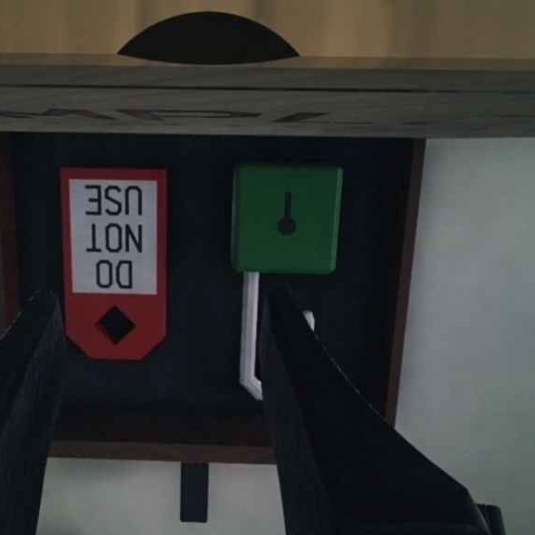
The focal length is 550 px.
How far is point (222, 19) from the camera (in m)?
0.137
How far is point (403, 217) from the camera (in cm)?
17.8
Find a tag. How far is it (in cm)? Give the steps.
Location: (112, 199)
Endpoints: (112, 358), (113, 167)
Size in pixels = sqrt((113 - 112)**2 + (358 - 167)**2) = 191 px
Physical size ~ 6.9 cm
Distance = focal length * physical size / size in pixels = 550 * 6.9 / 191 = 19.9 cm
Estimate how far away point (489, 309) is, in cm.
20.9
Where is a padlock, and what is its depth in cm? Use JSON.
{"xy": [293, 228], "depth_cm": 17.7}
